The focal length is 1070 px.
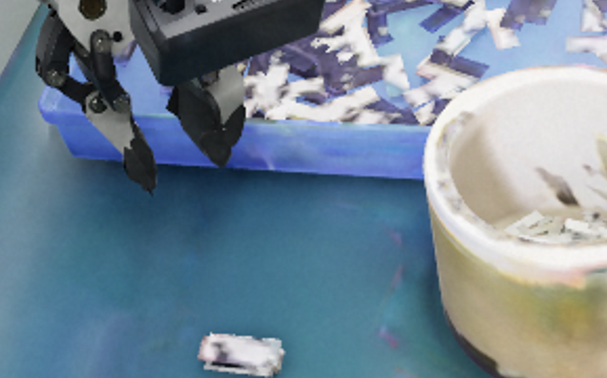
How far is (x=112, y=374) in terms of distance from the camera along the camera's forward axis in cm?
51.6

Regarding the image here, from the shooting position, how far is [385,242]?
541mm

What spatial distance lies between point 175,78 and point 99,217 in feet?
0.72

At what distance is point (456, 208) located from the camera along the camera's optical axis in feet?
1.40

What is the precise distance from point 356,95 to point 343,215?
0.08m

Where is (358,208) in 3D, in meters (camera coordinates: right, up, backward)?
(0.028, -0.010, -0.558)

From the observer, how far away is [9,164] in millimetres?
624

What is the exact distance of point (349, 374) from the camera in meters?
0.50

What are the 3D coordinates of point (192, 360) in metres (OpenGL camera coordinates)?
(-0.053, -0.082, -0.515)

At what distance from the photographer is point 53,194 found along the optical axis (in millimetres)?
602

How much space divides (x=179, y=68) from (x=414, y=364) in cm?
19.2

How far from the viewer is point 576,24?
60.5 cm

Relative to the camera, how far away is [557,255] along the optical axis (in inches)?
15.91

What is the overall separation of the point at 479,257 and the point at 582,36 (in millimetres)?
222
